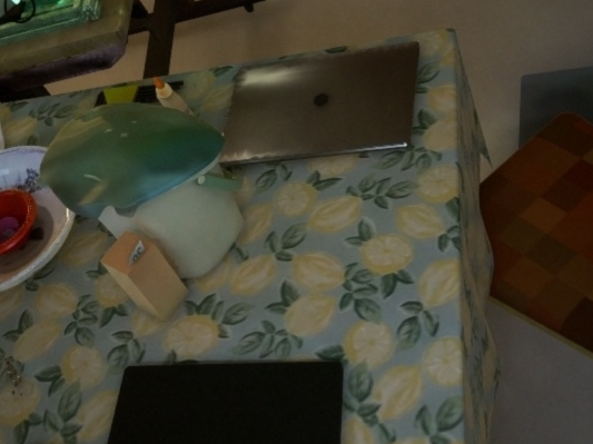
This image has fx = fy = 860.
* **distance camera to the green lidded container (meters):** 1.23
* **the flat electronic gadget near x=255, y=131 maximum length (meters):** 0.35
* **camera range to the flat electronic gadget near x=255, y=131 (meters):** 1.53
